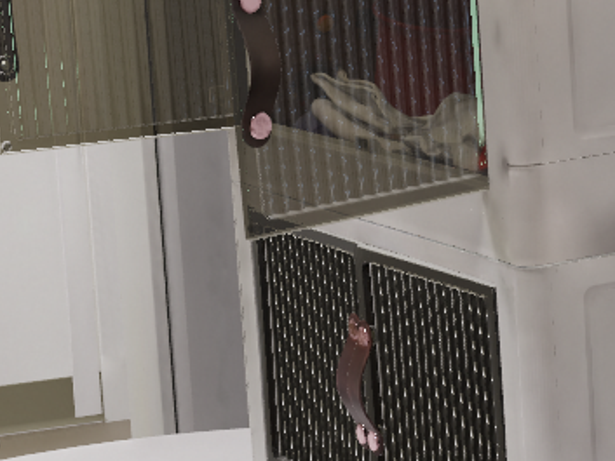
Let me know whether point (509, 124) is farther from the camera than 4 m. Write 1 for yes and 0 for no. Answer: 0
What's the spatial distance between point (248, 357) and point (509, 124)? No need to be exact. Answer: 0.5 m
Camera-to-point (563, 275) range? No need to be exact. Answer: 1.6 m
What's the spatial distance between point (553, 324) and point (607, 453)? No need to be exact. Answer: 0.1 m
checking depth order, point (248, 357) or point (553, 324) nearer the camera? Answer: Point (553, 324)
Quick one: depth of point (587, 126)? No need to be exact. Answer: 1.6 m
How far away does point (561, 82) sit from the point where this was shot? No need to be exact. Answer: 1.5 m
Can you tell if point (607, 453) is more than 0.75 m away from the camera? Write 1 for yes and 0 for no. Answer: 1
